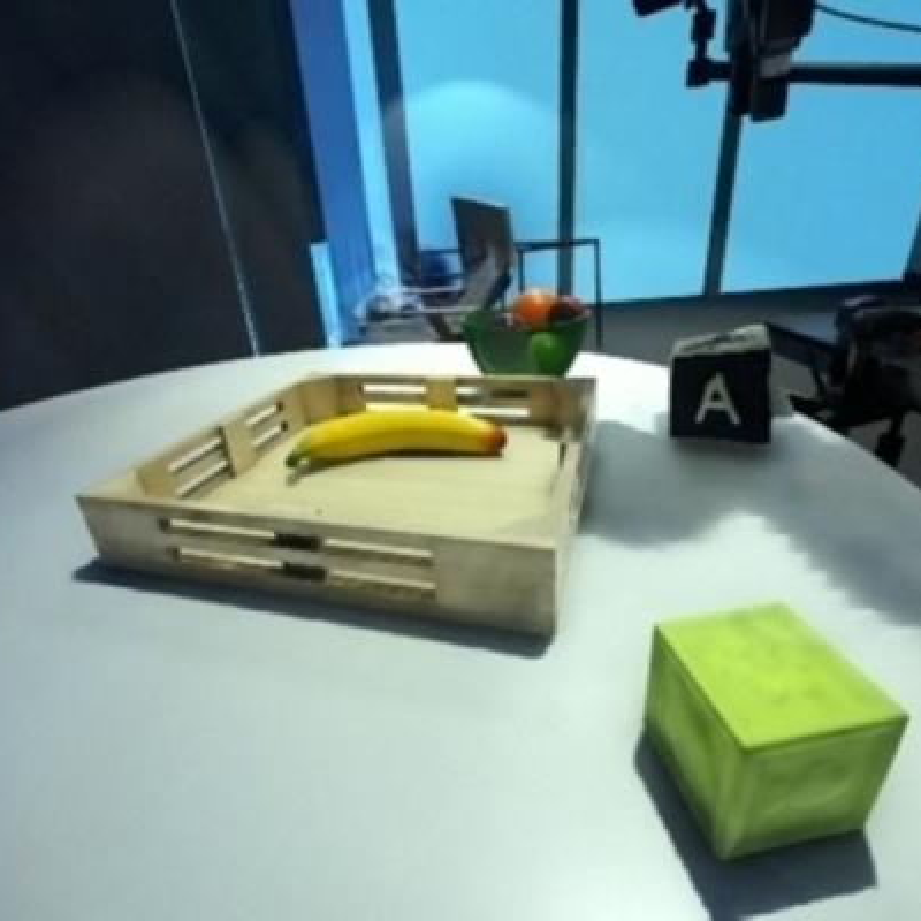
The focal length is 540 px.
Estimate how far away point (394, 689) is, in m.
0.249
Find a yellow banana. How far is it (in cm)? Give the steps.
Location: (321, 443)
Opposite edges: (302, 441), (497, 425)
Span in the image = √((497 - 302)² + (441 - 425)²) = 196 px
True span ≈ 16.5 cm
Distance = focal length × true span / span in the image = 540 × 16.5 / 196 = 45.5 cm
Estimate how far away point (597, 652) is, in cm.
26.1
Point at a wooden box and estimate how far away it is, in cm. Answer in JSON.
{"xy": [440, 510], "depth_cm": 38.7}
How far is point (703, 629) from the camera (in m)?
0.198
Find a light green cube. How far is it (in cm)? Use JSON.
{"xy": [797, 767], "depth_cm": 16.3}
